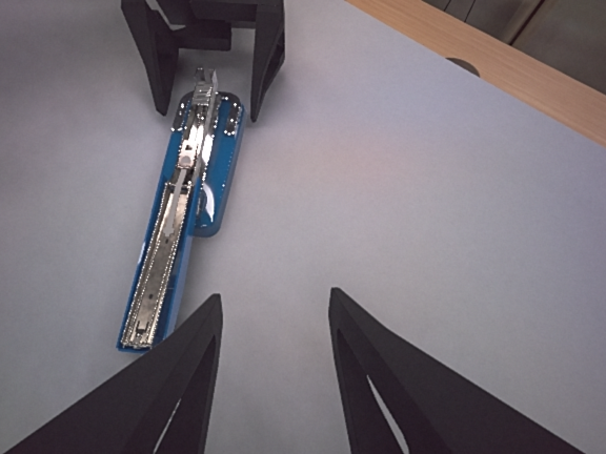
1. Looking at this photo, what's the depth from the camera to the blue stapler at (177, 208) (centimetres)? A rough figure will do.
19 cm.
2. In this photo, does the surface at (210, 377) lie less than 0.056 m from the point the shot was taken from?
No.
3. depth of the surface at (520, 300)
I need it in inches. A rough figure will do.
8 in.
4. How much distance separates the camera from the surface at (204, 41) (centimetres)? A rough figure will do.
26 cm.
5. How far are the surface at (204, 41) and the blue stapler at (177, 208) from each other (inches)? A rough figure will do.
7 in.
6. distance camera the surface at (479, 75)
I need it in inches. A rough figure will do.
13 in.
